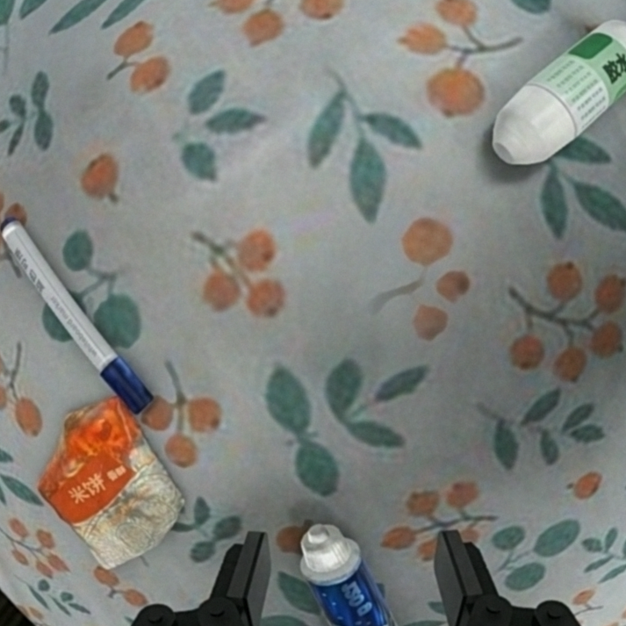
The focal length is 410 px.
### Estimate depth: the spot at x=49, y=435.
23.5 centimeters

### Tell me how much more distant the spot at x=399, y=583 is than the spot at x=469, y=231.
3.9 centimeters

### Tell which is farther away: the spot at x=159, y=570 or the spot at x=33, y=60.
the spot at x=159, y=570

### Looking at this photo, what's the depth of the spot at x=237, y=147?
19.5 centimeters

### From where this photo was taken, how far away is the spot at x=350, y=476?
21.9 centimeters

